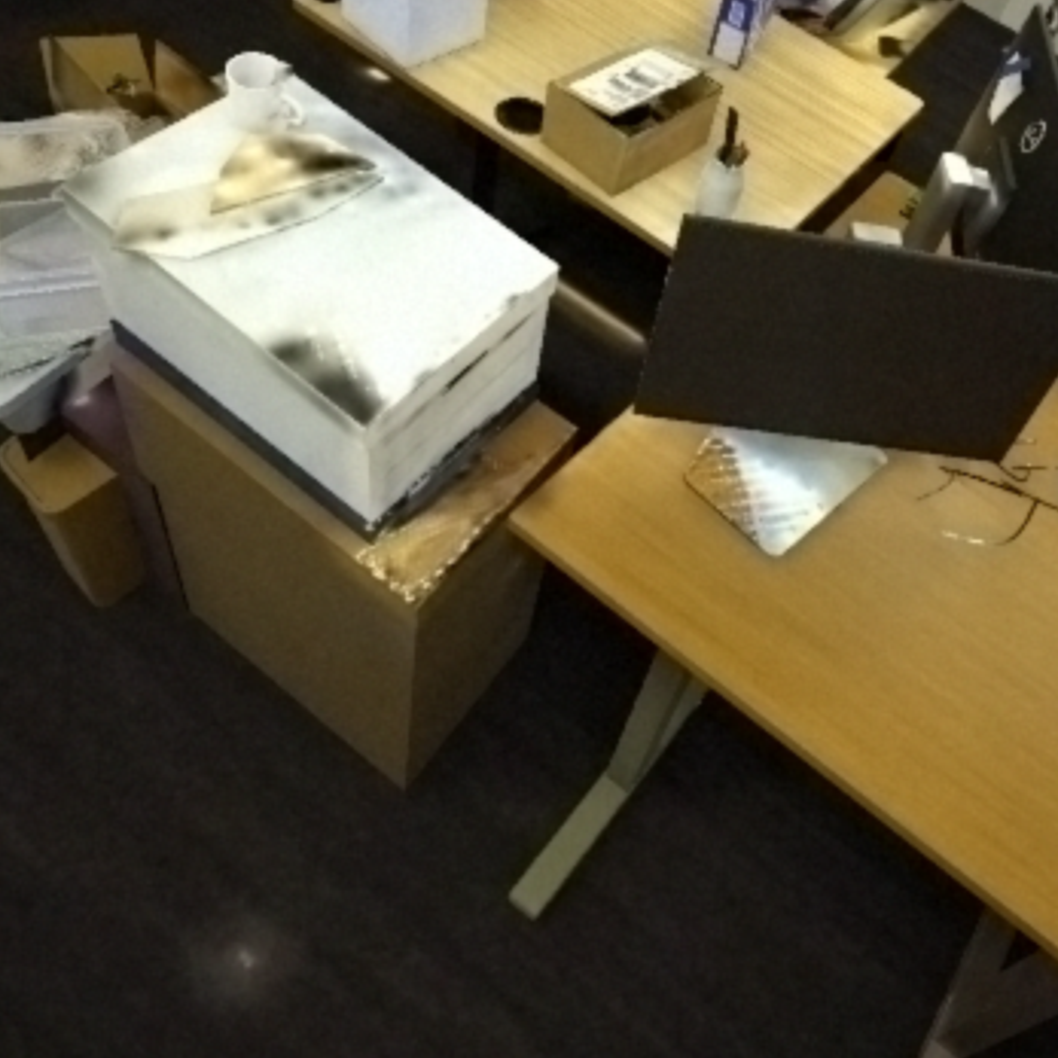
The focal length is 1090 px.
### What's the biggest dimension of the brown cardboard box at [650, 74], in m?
Judging from the image, the brown cardboard box at [650, 74] is about 0.30 metres long.

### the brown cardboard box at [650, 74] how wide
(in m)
The breadth of the brown cardboard box at [650, 74] is about 0.20 metres.

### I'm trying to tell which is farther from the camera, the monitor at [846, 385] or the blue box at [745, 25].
Of the monitor at [846, 385] and the blue box at [745, 25], the one farther from the camera is the blue box.

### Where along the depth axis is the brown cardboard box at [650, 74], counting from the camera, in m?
From where the picture was taken, the brown cardboard box at [650, 74] is about 1.68 metres away.

